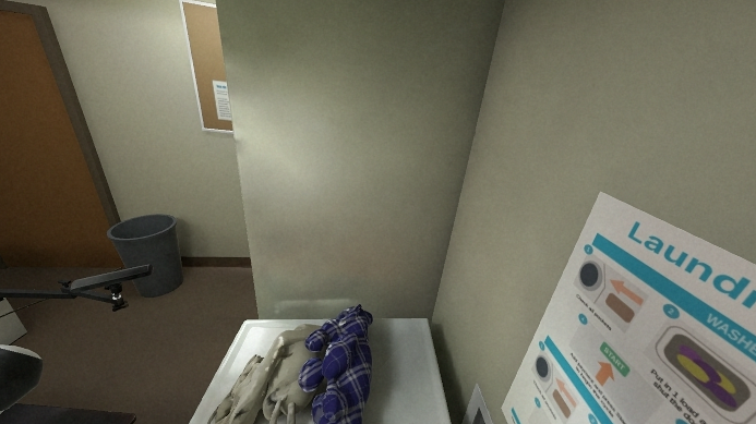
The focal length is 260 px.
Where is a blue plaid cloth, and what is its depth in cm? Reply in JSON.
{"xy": [330, 412], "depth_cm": 58.2}
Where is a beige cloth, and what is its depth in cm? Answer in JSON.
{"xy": [282, 395], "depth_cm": 64.7}
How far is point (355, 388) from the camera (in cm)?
64.9
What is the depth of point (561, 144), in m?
0.50
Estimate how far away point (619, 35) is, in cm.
40.1
